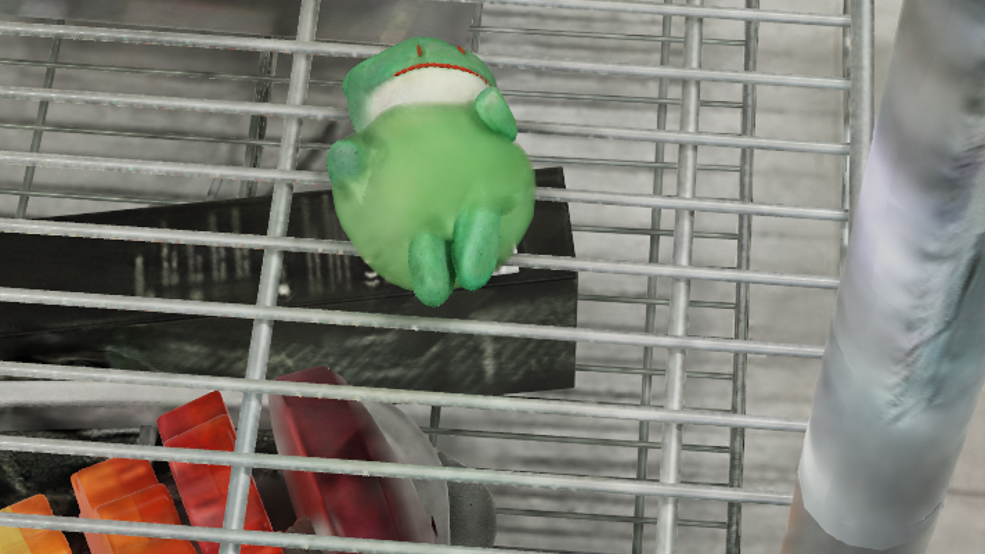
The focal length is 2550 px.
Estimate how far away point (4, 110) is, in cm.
152.6
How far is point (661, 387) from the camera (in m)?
1.429
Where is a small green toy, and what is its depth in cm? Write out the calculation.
Pixel: (464, 220)
Edges: (334, 209), (517, 132)
Apparent size = √((517 − 334)² + (209 − 132)²) = 199 px
True size ≈ 4.9 cm
Distance from the camera = focal length × true size / apparent size = 2550 × 4.9 / 199 = 62.8 cm
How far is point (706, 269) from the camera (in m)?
0.644
